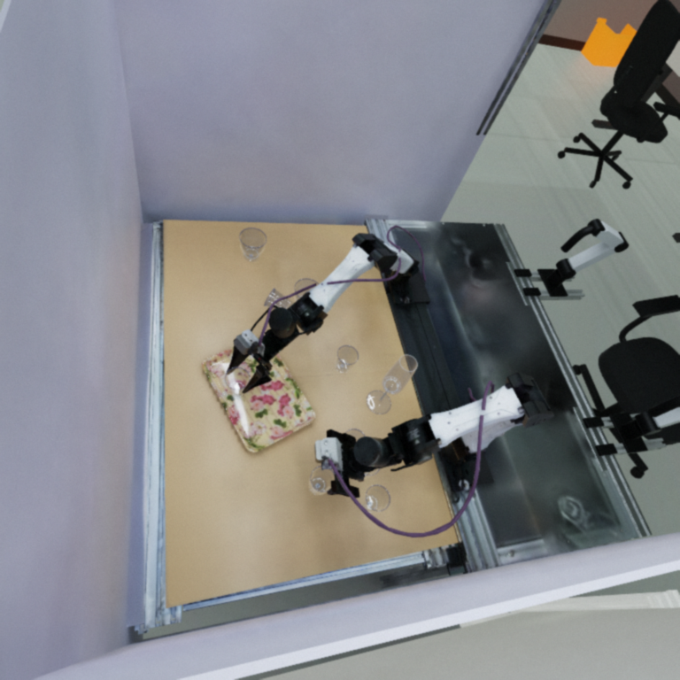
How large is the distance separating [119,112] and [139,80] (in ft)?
0.608

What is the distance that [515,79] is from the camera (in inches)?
52.91

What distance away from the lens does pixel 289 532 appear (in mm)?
1090

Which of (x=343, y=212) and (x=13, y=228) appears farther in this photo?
(x=343, y=212)

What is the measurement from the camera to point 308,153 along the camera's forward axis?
143.2cm

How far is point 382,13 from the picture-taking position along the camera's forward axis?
1136mm

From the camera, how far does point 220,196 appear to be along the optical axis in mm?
1505

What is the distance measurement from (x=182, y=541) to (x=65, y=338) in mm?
653

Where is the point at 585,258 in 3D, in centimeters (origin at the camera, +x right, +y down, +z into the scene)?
(88.9, -29.3, 164.7)

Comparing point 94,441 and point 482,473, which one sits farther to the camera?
point 482,473

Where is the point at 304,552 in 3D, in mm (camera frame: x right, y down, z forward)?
(-85, 501, 1075)

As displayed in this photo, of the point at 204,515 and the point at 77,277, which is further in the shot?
the point at 204,515

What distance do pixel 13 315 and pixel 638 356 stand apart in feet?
7.752

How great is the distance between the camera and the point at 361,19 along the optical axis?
1.139 m

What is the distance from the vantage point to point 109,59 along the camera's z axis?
92.7 centimetres

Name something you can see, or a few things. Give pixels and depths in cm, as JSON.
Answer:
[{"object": "wide clear tumbler", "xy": [251, 236], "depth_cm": 147.1}, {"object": "tall clear glass", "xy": [397, 370], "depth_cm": 112.9}]

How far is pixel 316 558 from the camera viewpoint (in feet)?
3.526

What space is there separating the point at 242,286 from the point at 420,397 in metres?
0.646
